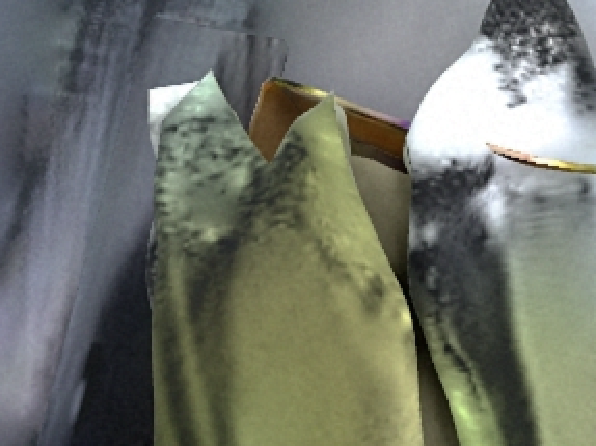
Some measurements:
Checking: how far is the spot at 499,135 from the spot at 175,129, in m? Roughly 0.083 metres
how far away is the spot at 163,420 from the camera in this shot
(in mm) Roughly 149 millimetres
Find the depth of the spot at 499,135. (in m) Roughly 0.176 metres
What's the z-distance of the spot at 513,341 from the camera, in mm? Roughly 160 millimetres
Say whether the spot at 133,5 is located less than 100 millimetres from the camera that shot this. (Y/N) N
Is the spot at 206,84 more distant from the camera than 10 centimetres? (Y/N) Y
